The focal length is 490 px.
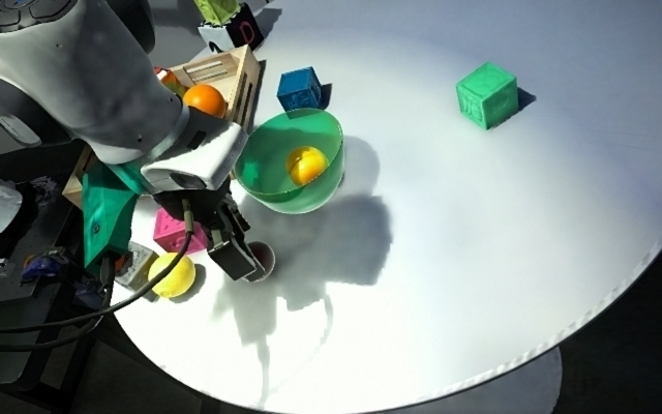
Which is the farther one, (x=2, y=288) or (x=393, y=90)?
(x=2, y=288)

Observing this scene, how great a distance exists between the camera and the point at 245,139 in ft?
1.455

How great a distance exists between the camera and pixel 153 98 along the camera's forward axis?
404 millimetres

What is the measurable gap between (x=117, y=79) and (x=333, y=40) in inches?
23.53

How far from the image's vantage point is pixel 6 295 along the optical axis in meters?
0.887

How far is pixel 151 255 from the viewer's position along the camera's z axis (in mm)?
655

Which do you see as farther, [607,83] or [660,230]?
[607,83]

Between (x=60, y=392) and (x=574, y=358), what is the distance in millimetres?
1812

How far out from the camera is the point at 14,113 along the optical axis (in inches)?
15.36

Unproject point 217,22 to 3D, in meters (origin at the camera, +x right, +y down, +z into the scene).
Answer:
(-0.211, -0.344, 0.923)

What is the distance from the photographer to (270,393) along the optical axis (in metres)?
0.537

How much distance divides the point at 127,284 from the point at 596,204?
56.7 cm

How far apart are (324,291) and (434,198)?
17.9cm

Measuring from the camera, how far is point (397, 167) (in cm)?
66.8

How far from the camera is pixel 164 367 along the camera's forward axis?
0.605 m

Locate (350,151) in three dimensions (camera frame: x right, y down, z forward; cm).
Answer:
(2.8, -8.0, 71.8)

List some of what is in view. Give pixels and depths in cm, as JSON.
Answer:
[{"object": "green block", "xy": [480, 106], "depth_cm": 62.7}]

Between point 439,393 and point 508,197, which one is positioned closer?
point 439,393
